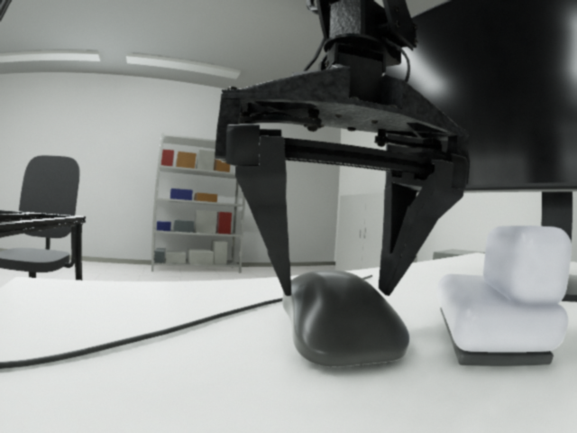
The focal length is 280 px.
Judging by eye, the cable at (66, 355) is 8.6 centimetres from the camera.
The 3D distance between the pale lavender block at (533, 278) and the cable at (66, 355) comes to 22.5 centimetres.
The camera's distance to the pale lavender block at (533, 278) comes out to 10.0 centimetres.
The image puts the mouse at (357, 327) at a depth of 12.7 centimetres.
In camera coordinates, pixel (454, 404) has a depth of 8.1 centimetres.
